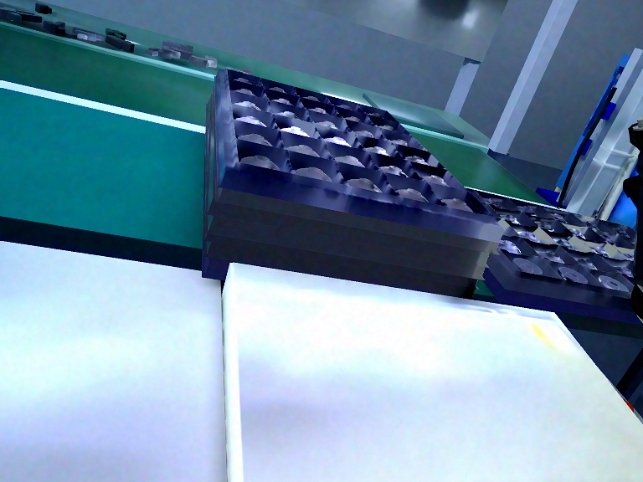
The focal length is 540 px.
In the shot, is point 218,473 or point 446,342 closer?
point 218,473

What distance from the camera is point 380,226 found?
1.734 feet

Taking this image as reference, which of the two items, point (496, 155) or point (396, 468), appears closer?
point (396, 468)

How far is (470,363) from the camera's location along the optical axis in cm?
48.1

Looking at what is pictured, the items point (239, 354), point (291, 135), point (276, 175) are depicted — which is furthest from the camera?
point (291, 135)

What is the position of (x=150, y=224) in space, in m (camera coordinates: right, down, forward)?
(-0.182, -0.017, 0.574)

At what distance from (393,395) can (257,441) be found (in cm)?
12.2

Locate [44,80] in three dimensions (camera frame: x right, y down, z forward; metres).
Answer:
(-0.461, -0.267, 0.901)

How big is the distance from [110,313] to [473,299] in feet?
1.227

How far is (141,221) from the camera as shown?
57.4 centimetres

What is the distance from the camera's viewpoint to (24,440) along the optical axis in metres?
0.324

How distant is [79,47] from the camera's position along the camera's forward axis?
1165 millimetres

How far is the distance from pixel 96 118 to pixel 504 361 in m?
0.659

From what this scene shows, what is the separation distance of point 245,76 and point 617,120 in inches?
28.37

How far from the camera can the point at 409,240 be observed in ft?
1.781

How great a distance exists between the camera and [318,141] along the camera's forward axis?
630 mm

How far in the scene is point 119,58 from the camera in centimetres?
117.6
